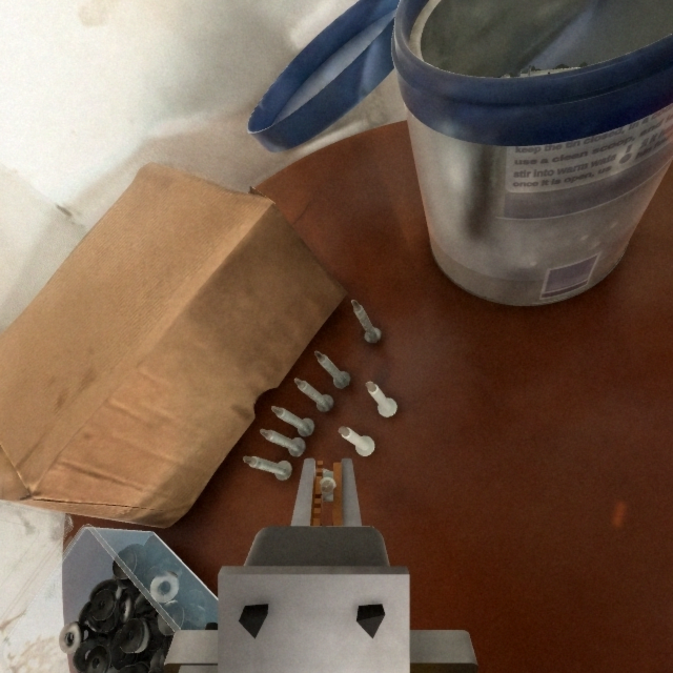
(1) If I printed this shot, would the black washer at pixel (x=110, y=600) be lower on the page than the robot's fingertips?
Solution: Yes.
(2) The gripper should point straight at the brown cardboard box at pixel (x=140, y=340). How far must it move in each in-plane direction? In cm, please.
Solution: Left by 10.7 cm, up by 1.9 cm.
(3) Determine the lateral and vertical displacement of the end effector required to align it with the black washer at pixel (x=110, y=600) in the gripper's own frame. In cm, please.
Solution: Left by 13.4 cm, down by 13.3 cm.
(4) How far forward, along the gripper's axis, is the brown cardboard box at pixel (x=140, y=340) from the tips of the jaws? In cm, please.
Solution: 8.4 cm.
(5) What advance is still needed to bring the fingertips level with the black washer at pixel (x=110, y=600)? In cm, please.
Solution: 3.6 cm.
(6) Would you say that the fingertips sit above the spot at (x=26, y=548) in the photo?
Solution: Yes.
